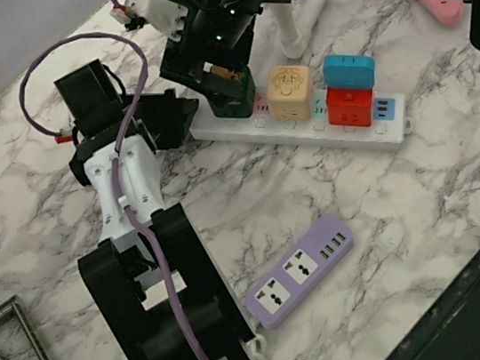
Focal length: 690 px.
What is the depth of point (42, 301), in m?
0.920
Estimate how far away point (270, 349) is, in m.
0.850
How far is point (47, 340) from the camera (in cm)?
89.4
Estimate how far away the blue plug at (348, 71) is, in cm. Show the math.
True size ≈ 6.6 cm
Opposite edges: (322, 70), (375, 73)
Size in pixels = √((375 - 322)² + (73 - 70)²) = 53 px
Depth = focal length · true size / size in pixels = 690 · 6.6 / 53 = 85.9 cm
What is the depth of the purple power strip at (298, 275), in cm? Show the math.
True size ≈ 5.5 cm
Opposite edges: (280, 259), (313, 289)
Size in pixels = √((313 - 280)² + (289 - 259)²) = 45 px
Depth = focal length · true size / size in pixels = 690 · 5.5 / 45 = 84.3 cm
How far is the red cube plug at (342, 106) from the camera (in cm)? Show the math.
True size ≈ 6.1 cm
Opposite edges: (326, 106), (373, 106)
Size in pixels = 373 - 326 = 47 px
Depth = focal length · true size / size in pixels = 690 · 6.1 / 47 = 89.6 cm
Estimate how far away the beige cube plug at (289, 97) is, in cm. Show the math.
True size ≈ 7.7 cm
Opposite edges: (289, 65), (289, 120)
Size in pixels = 120 - 65 = 55 px
Depth = focal length · true size / size in pixels = 690 · 7.7 / 55 = 96.6 cm
